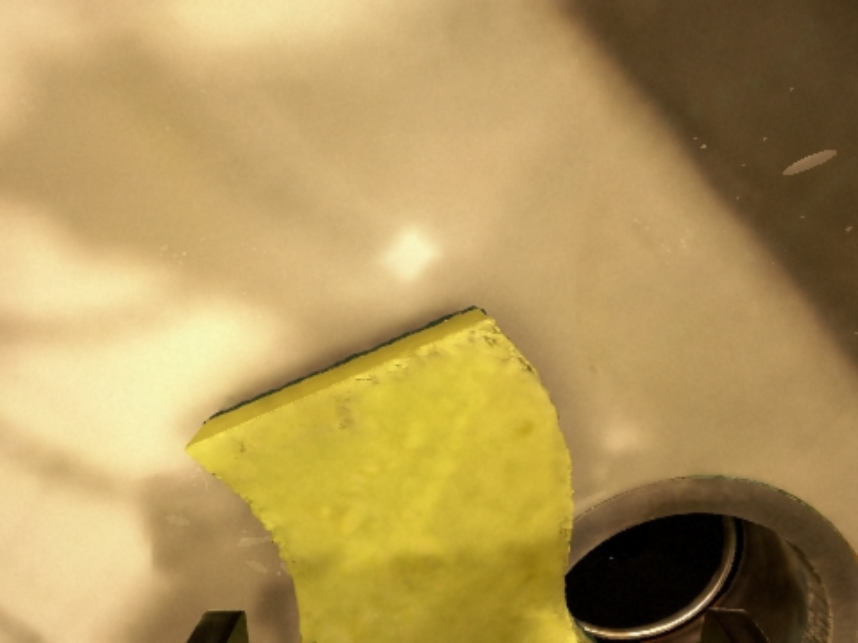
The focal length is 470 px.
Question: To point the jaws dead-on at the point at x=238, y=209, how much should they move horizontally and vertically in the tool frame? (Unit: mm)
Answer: 52 mm left and 82 mm up

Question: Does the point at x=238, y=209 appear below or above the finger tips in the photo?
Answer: above

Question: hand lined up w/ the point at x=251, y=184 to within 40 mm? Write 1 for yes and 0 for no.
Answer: 0

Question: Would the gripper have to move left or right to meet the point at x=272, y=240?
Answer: left

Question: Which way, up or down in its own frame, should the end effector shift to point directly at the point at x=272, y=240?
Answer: up

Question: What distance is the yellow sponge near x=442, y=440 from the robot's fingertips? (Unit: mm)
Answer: 35 mm

